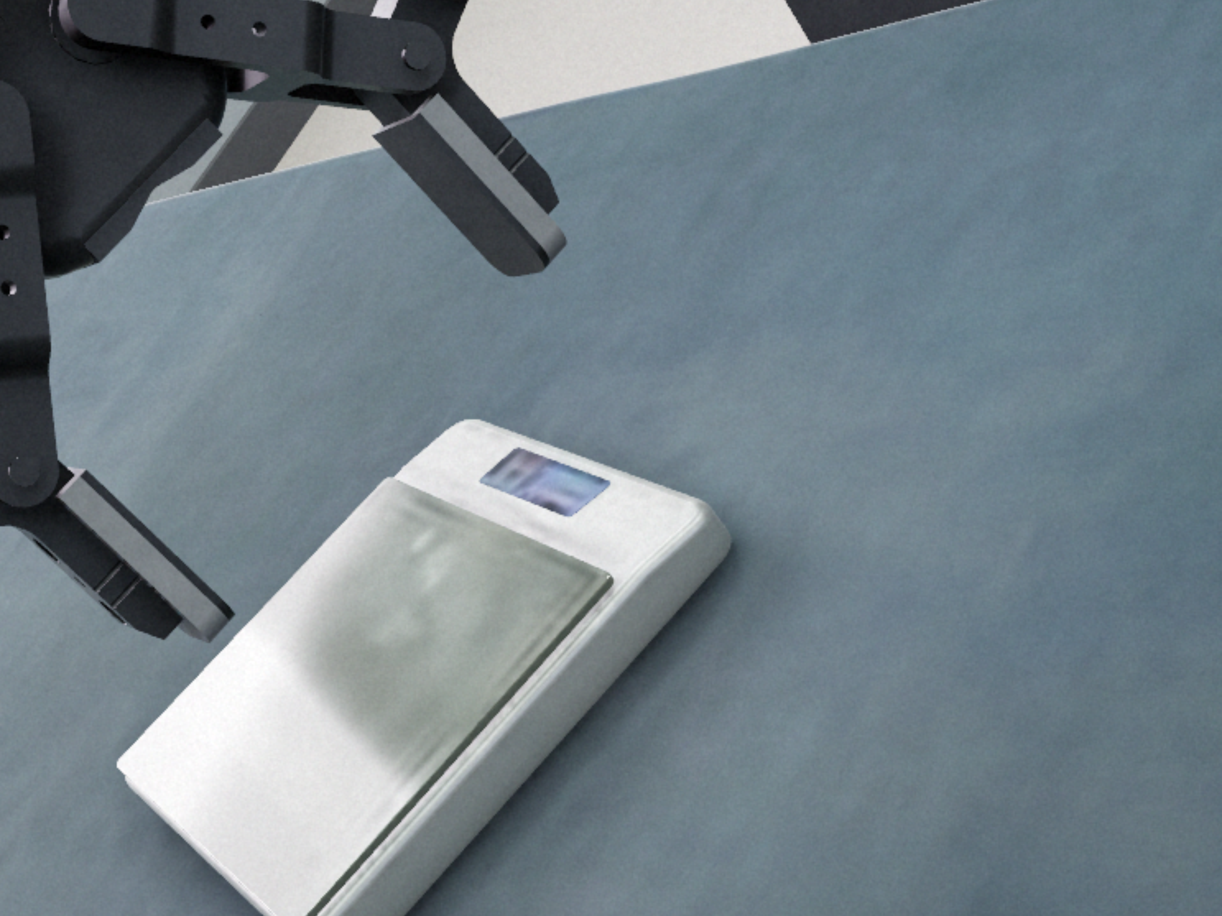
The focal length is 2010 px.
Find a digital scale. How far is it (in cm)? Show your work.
Location: (291, 788)
Opposite edges: (224, 878), (612, 468)
Size in pixels = √((612 − 224)² + (878 − 468)²) = 564 px
True size ≈ 12.6 cm
Depth = focal length × true size ÷ size in pixels = 2010 × 12.6 ÷ 564 = 44.9 cm
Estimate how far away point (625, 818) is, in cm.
39.6
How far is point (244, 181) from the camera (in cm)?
75.5
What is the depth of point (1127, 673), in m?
0.346
